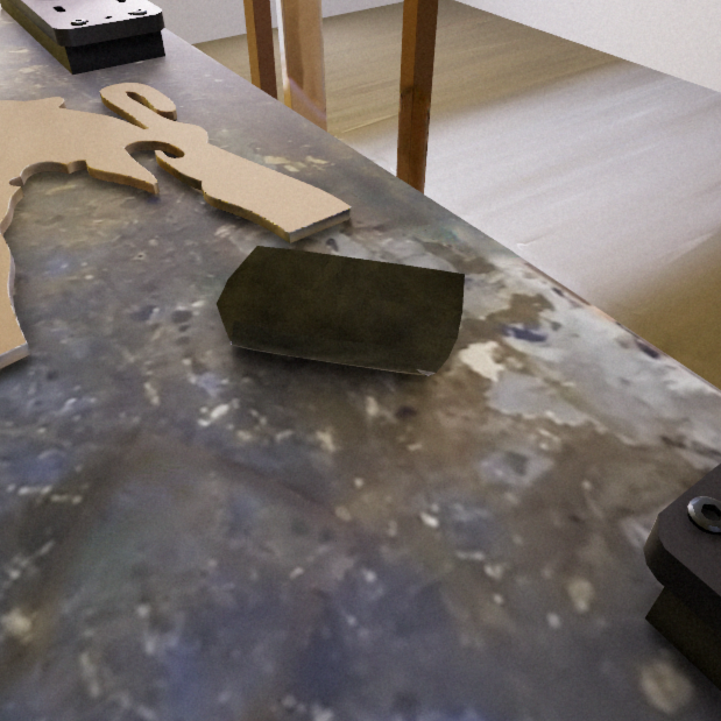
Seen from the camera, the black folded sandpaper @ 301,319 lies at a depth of 23.7 cm.
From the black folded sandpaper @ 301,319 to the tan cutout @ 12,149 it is 20.2 cm.
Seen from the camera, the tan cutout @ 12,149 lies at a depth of 33.3 cm.
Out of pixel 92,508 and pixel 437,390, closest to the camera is pixel 92,508.
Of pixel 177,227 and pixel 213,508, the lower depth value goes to pixel 213,508.
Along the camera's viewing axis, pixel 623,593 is 16.6 cm out.
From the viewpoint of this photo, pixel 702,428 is 20.7 cm away.
